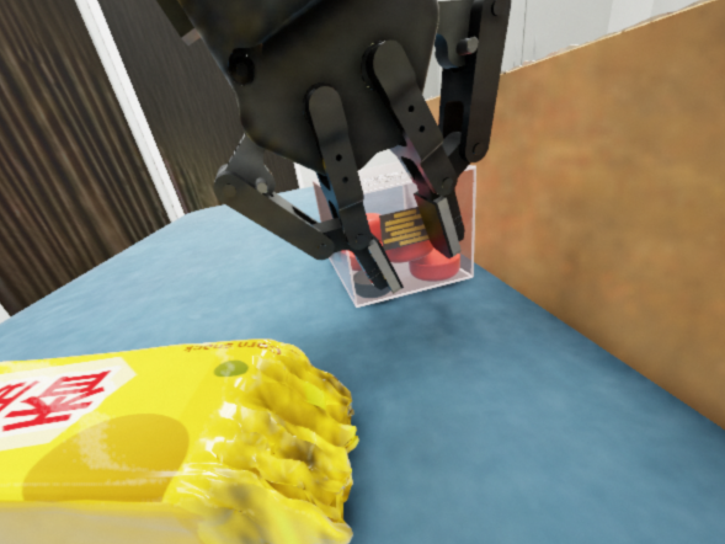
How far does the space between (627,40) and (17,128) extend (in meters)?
0.73

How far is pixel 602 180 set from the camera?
12.8 centimetres

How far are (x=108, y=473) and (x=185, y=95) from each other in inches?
38.72

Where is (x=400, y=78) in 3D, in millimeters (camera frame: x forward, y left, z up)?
(117, -12, 68)

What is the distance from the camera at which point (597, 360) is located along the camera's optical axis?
135 mm

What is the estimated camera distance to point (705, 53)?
9.5cm

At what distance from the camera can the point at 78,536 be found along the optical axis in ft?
0.21

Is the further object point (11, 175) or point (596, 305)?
point (11, 175)

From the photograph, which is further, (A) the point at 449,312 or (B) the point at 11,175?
(B) the point at 11,175

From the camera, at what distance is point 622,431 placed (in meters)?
0.10

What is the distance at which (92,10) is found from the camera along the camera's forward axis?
1.982 ft

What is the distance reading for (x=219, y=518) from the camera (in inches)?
2.39

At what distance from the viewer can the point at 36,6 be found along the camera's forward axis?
49.9cm

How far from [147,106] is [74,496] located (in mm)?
910

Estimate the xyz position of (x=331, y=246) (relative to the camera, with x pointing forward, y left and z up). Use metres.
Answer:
(0.145, 0.017, 0.011)

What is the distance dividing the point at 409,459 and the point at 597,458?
2.21 inches

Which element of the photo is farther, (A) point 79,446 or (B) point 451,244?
(B) point 451,244
